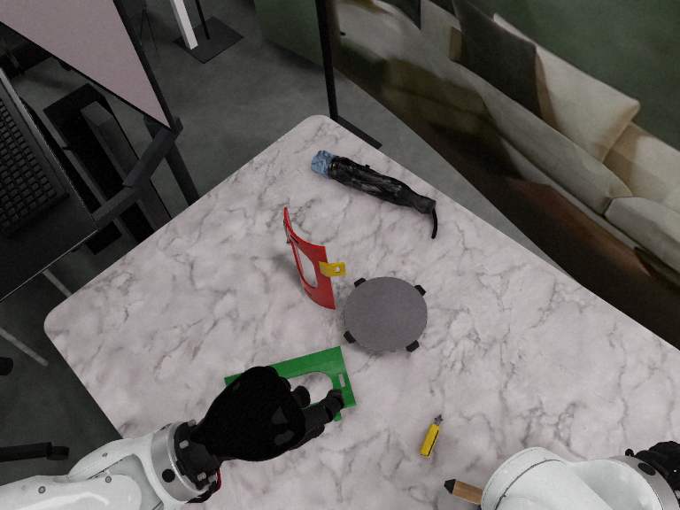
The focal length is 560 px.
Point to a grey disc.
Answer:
(379,318)

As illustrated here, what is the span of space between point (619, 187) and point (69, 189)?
1018mm

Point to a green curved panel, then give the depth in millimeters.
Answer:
(316, 363), 873 millimeters

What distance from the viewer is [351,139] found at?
114.6cm

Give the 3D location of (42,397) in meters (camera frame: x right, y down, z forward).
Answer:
(-0.898, 0.432, 1.680)

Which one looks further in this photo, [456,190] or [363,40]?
[456,190]

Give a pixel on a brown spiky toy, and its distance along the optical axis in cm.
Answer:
(475, 498), 69.3 cm

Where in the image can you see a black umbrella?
(412,199)

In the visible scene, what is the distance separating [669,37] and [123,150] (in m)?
1.137

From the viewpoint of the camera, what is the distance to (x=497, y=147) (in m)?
1.271

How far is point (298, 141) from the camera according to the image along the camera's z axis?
45.45 inches

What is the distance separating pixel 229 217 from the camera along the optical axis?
106.0 cm

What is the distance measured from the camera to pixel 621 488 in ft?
1.460

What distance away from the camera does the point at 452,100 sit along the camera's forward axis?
133.4cm

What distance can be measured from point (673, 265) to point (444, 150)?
0.671m

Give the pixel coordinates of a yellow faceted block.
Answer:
(434,428)

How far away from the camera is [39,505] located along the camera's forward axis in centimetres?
52.7

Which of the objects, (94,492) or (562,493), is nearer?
(562,493)

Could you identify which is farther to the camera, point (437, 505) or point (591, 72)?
point (591, 72)

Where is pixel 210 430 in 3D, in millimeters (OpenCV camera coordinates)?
(-134, 182, 576)

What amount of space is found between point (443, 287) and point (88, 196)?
1314 mm

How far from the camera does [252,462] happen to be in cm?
81.2
